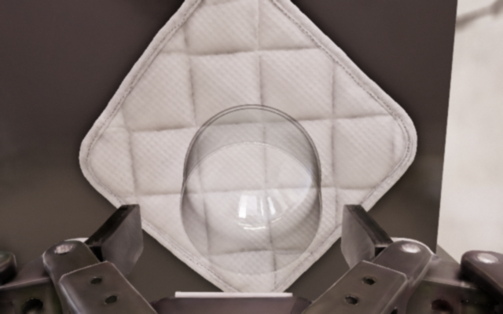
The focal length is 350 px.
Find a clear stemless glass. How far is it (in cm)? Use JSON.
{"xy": [246, 156], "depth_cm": 26.6}
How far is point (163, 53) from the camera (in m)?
0.26
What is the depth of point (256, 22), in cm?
25.3
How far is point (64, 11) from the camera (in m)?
0.26
